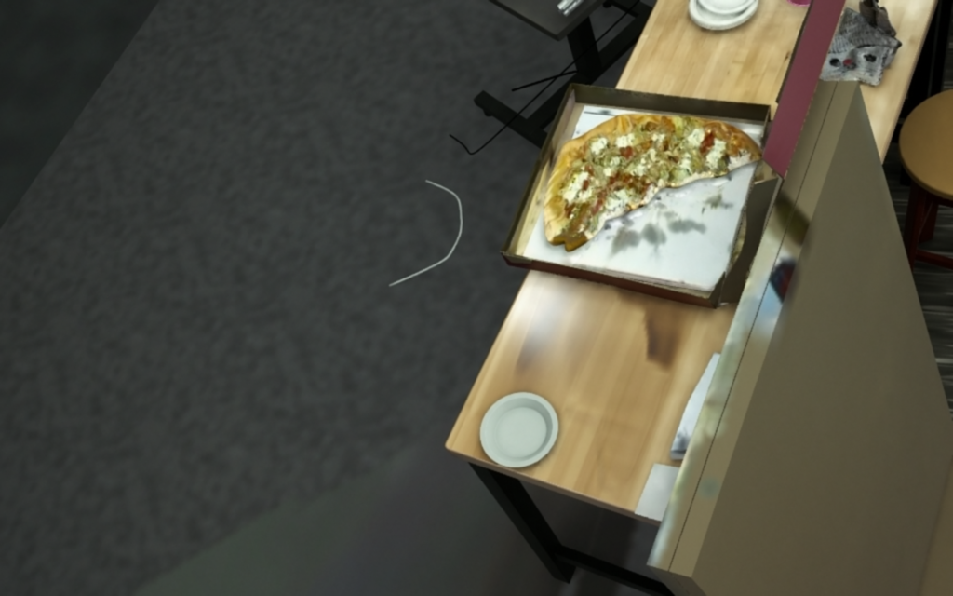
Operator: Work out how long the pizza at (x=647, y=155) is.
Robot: Approximately 0.4 meters.
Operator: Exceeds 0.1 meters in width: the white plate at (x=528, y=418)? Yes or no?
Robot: Yes.
